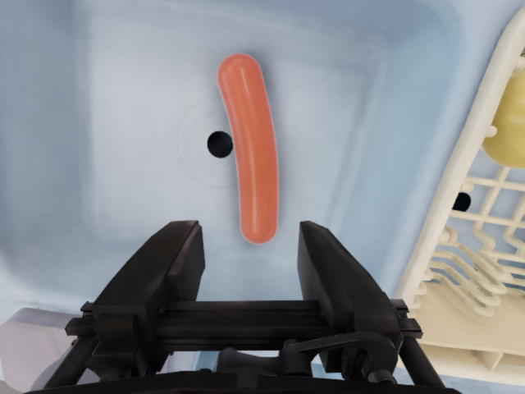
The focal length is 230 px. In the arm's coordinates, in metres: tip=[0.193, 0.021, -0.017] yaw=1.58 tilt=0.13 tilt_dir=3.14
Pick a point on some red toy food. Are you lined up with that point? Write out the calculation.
Red toy food: at (246, 113)
Going straight down, the gripper lands at: (254, 214)
Offset right in the picture ≈ -0.004 m
Offset up in the picture ≈ 0.058 m
Picture right, in the arm's axes = (cos(yaw), sin(yaw)) = (cos(1.58), sin(1.58)) = (-0.009, 1.000)
Picture up, in the arm's axes = (-sin(yaw), cos(yaw)) = (-1.000, -0.009)
Move = offset right × picture right + offset up × picture up = -0.004 × (-0.009, 1.000) + 0.058 × (-1.000, -0.009) = (-0.058, -0.005) m
Goal = tip + move = (0.193, 0.021) + (-0.058, -0.005) = (0.135, 0.016) m
Distance to move = √((-0.058)² + (-0.005)²) = 0.058 m
Lined up (within 0.02 m)? 0.058 ≥ 0.02, so no
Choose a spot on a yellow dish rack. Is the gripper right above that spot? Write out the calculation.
Yellow dish rack: at (486, 325)
Going straight down, the gripper lands at: (254, 214)
Offset right in the picture ≈ 0.142 m
Offset up in the picture ≈ -0.065 m
Picture right, in the arm's axes = (cos(yaw), sin(yaw)) = (cos(1.58), sin(1.58)) = (-0.009, 1.000)
Picture up, in the arm's axes = (-sin(yaw), cos(yaw)) = (-1.000, -0.009)
Move = offset right × picture right + offset up × picture up = 0.142 × (-0.009, 1.000) + (-0.065) × (-1.000, -0.009) = (0.064, 0.143) m
Goal = tip + move = (0.193, 0.021) + (0.064, 0.143) = (0.257, 0.164) m
Distance to move = √(0.064² + 0.143²) = 0.157 m
Lined up (within 0.02 m)? 0.157 ≥ 0.02, so no
